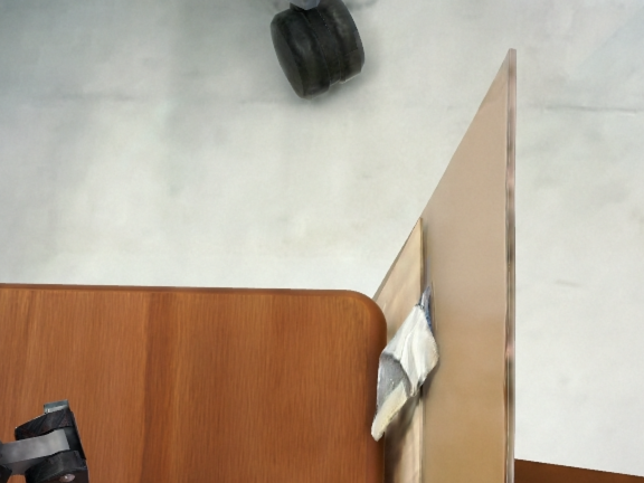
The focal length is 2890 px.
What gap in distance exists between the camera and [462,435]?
3.819 feet

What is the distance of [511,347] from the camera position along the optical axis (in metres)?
1.104

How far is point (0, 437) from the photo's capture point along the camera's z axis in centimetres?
126.5

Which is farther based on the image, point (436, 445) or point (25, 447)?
point (436, 445)

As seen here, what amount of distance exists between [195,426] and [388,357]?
9.0 centimetres

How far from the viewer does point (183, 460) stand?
1.259m

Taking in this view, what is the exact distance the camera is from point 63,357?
128.2cm

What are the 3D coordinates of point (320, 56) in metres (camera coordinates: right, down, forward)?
(-0.001, -0.137, 2.149)

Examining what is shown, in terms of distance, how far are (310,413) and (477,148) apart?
0.150 meters

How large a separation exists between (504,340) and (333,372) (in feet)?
0.589

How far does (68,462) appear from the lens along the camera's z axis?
42.00 inches

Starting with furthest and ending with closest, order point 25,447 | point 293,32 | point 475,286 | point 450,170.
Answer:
point 293,32, point 450,170, point 475,286, point 25,447

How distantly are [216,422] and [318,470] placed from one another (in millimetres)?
50

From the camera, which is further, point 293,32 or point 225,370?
point 293,32

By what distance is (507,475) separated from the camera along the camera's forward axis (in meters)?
1.081

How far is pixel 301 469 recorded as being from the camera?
1256mm

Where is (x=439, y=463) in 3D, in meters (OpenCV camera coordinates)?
(0.049, 0.092, 1.198)
